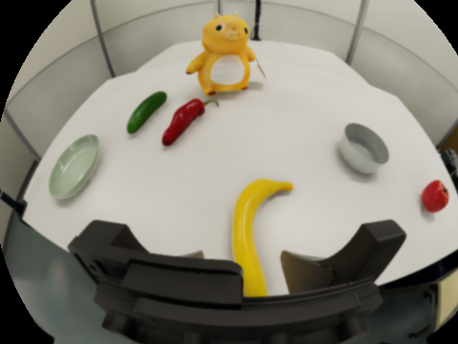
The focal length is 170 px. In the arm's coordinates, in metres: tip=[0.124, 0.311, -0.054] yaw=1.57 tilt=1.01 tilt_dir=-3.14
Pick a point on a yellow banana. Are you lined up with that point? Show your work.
Yellow banana: pixel (254, 197)
Going straight down, the gripper lands at: (241, 259)
Error right in the image ≈ 0.017 m
Error up in the image ≈ 0.083 m
Image right, in the arm's axes = (cos(yaw), sin(yaw)) = (cos(1.57), sin(1.57)) = (0.001, 1.000)
Image up, in the arm's axes = (-sin(yaw), cos(yaw)) = (-1.000, 0.001)
Move = error right × image right + error up × image up = 0.017 × (0.001, 1.000) + 0.083 × (-1.000, 0.001) = (-0.083, 0.017) m
Goal = tip + move = (0.124, 0.311) + (-0.083, 0.017) = (0.041, 0.328) m
Distance to move = √((-0.083)² + 0.017²) = 0.085 m
Lined up (within 0.02 m)? 0.085 ≥ 0.02, so no
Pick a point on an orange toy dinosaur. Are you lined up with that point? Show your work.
Orange toy dinosaur: pixel (212, 66)
Going straight down, the gripper lands at: (241, 259)
Error right in the image ≈ -0.073 m
Error up in the image ≈ 0.406 m
Image right, in the arm's axes = (cos(yaw), sin(yaw)) = (cos(1.57), sin(1.57)) = (0.001, 1.000)
Image up, in the arm's axes = (-sin(yaw), cos(yaw)) = (-1.000, 0.001)
Move = error right × image right + error up × image up = -0.073 × (0.001, 1.000) + 0.406 × (-1.000, 0.001) = (-0.406, -0.073) m
Goal = tip + move = (0.124, 0.311) + (-0.406, -0.073) = (-0.282, 0.238) m
Distance to move = √((-0.406)² + (-0.073)²) = 0.413 m
Lined up (within 0.02 m)? 0.413 ≥ 0.02, so no
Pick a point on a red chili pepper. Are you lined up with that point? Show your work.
Red chili pepper: pixel (180, 119)
Going straight down, the gripper lands at: (241, 259)
Error right in the image ≈ -0.126 m
Error up in the image ≈ 0.257 m
Image right, in the arm's axes = (cos(yaw), sin(yaw)) = (cos(1.57), sin(1.57)) = (0.001, 1.000)
Image up, in the arm's axes = (-sin(yaw), cos(yaw)) = (-1.000, 0.001)
Move = error right × image right + error up × image up = -0.126 × (0.001, 1.000) + 0.257 × (-1.000, 0.001) = (-0.257, -0.126) m
Goal = tip + move = (0.124, 0.311) + (-0.257, -0.126) = (-0.133, 0.185) m
Distance to move = √((-0.257)² + (-0.126)²) = 0.286 m
Lined up (within 0.02 m)? 0.286 ≥ 0.02, so no
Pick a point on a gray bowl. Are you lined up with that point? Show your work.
Gray bowl: pixel (369, 151)
Going straight down, the gripper lands at: (241, 259)
Error right in the image ≈ 0.308 m
Error up in the image ≈ 0.216 m
Image right, in the arm's axes = (cos(yaw), sin(yaw)) = (cos(1.57), sin(1.57)) = (0.001, 1.000)
Image up, in the arm's axes = (-sin(yaw), cos(yaw)) = (-1.000, 0.001)
Move = error right × image right + error up × image up = 0.308 × (0.001, 1.000) + 0.216 × (-1.000, 0.001) = (-0.216, 0.308) m
Goal = tip + move = (0.124, 0.311) + (-0.216, 0.308) = (-0.092, 0.619) m
Distance to move = √((-0.216)² + 0.308²) = 0.376 m
Lined up (within 0.02 m)? 0.376 ≥ 0.02, so no
